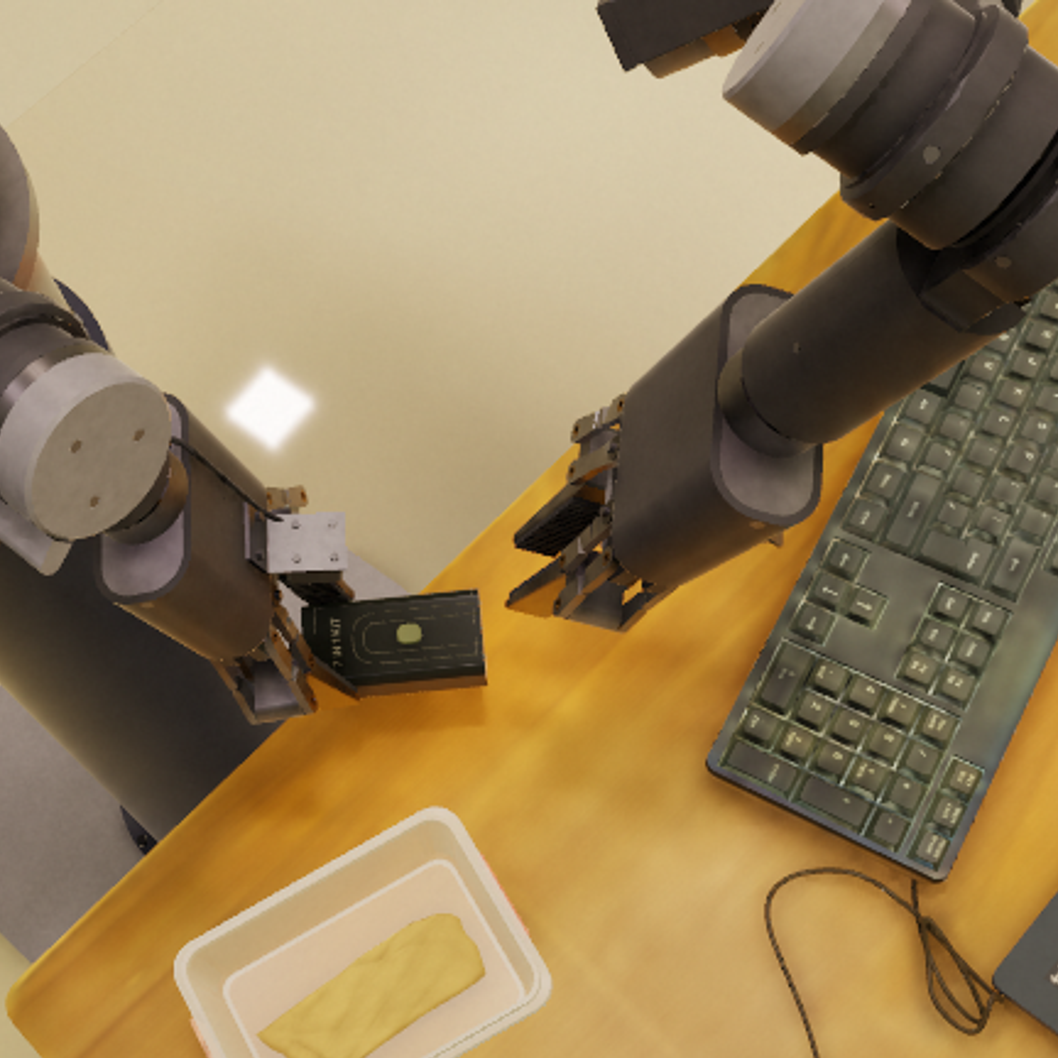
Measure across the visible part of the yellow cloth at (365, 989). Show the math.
Real size ≈ 4.0 cm
Edge pixels: (348, 965), (397, 1033)
Apparent size = √((397 − 348)² + (1033 − 965)²) = 84 px
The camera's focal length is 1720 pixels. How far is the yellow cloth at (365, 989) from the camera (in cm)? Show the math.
Distance = focal length × real size / apparent size = 1720 × 4.0 / 84 = 81.9 cm
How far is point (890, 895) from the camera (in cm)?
81.9
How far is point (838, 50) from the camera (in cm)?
44.2
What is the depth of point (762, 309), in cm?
61.6
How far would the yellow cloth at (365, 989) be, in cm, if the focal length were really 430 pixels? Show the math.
Distance = focal length × real size / apparent size = 430 × 4.0 / 84 = 20.5 cm
